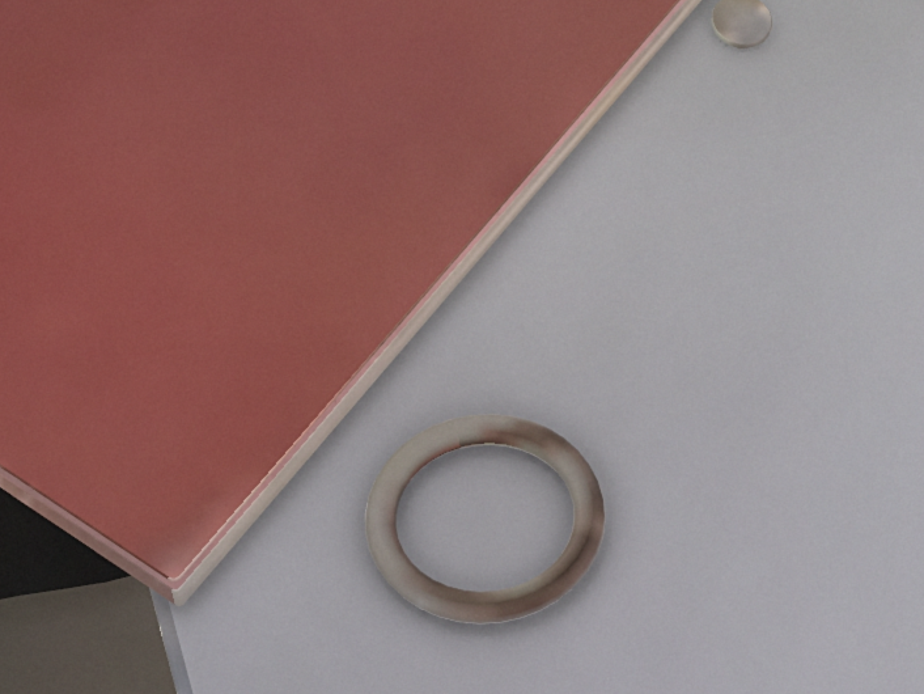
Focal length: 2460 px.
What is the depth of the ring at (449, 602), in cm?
80.5
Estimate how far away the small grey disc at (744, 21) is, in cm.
90.2
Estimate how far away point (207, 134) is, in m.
0.844
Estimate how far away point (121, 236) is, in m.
0.819
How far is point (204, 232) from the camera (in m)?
0.821
